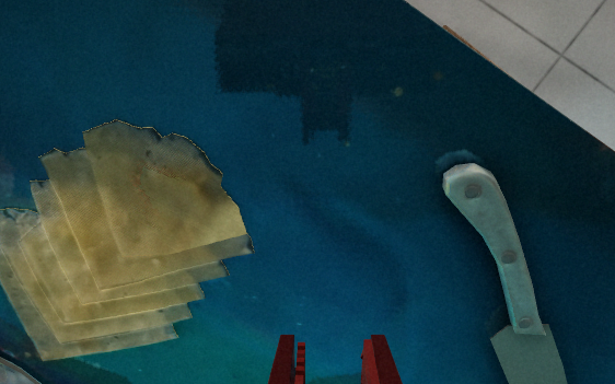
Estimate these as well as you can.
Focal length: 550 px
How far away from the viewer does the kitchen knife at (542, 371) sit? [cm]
27.5 centimeters.
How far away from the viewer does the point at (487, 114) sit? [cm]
22.6 centimeters.
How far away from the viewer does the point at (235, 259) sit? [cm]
26.0 centimeters.
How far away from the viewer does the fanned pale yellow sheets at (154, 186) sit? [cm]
24.2 centimeters.
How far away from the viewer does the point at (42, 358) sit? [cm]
28.7 centimeters.
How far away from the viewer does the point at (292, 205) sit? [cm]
24.6 centimeters.
